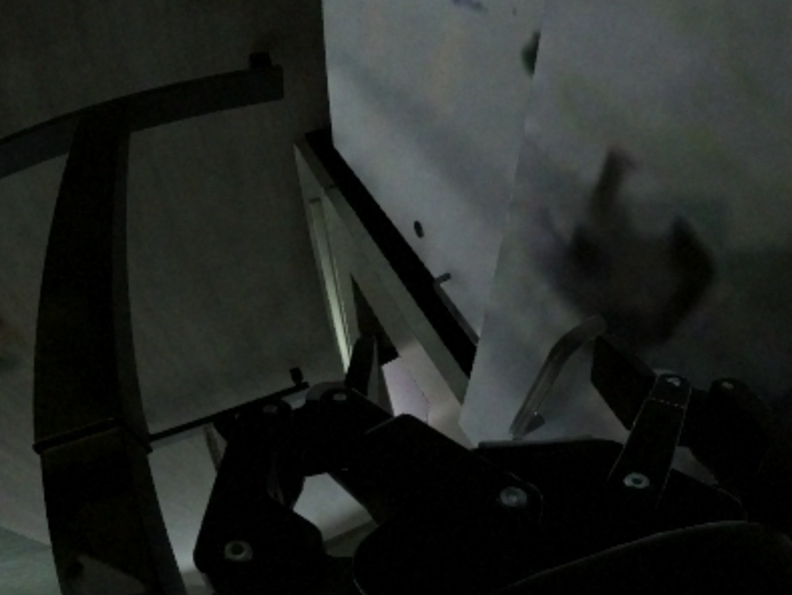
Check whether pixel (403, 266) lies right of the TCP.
no

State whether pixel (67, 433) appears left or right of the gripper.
left

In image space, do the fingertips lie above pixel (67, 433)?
yes

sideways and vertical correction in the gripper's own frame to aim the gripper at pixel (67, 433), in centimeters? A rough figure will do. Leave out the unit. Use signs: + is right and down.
[-25, 8]

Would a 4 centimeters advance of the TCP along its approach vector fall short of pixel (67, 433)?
no

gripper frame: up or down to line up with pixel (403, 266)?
down

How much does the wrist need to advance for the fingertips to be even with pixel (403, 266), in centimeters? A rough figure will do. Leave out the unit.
40

